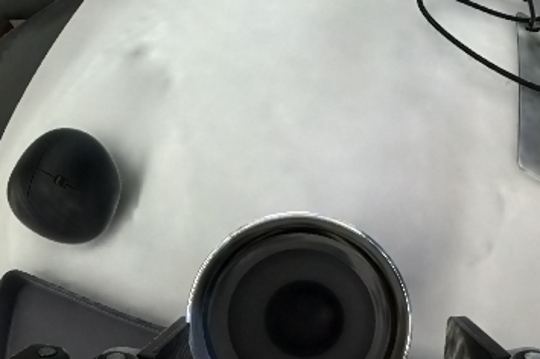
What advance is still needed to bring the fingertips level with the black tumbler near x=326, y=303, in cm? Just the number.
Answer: 11.1
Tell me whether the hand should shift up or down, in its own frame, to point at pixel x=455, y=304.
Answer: down
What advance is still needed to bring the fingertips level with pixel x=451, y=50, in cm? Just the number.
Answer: 20.1
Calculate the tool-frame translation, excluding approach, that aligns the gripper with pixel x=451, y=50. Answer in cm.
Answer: right 13.1, then up 20.0
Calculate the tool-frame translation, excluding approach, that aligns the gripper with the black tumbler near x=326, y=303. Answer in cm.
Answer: right 0.2, then down 2.0
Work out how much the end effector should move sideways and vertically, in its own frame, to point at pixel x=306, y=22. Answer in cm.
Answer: left 1.7, then up 22.9
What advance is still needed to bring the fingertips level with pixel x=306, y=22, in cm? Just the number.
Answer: 20.5
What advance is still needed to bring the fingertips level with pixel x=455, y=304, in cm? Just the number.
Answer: 12.0
